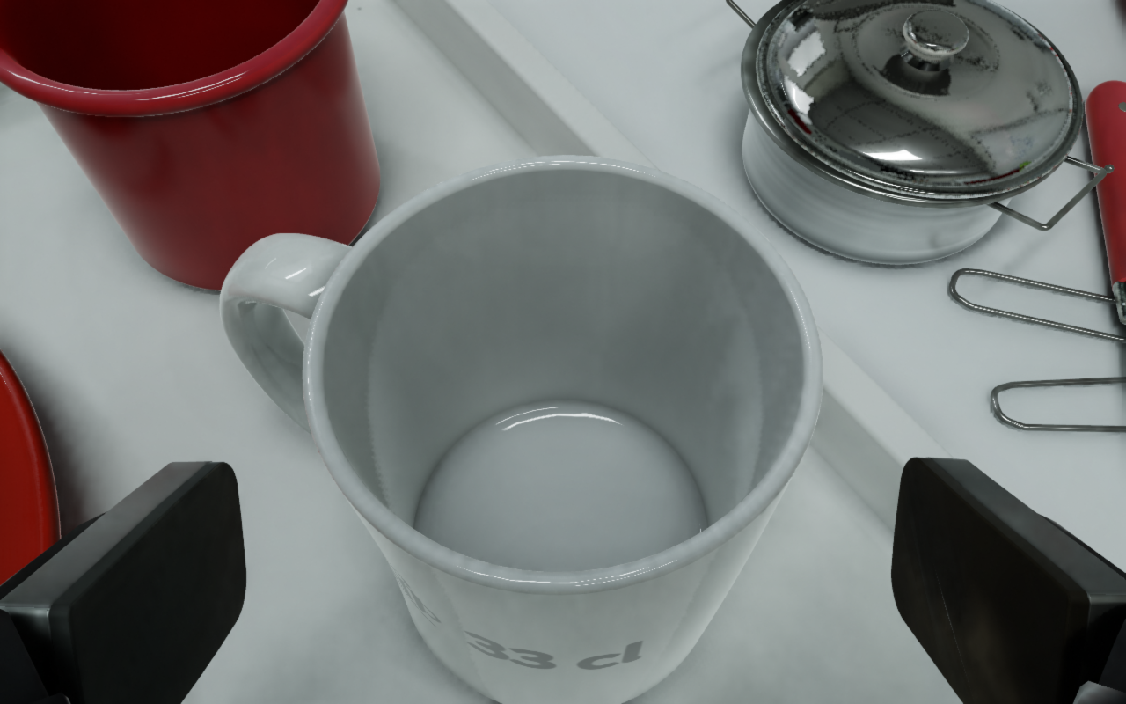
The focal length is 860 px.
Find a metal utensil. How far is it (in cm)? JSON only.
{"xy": [1094, 333], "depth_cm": 25.5}
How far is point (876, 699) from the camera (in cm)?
19.9
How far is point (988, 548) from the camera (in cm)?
8.8
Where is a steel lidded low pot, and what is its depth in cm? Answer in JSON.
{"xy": [859, 209], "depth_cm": 25.1}
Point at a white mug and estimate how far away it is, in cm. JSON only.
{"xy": [513, 452], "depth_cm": 22.4}
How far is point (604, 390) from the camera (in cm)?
22.2
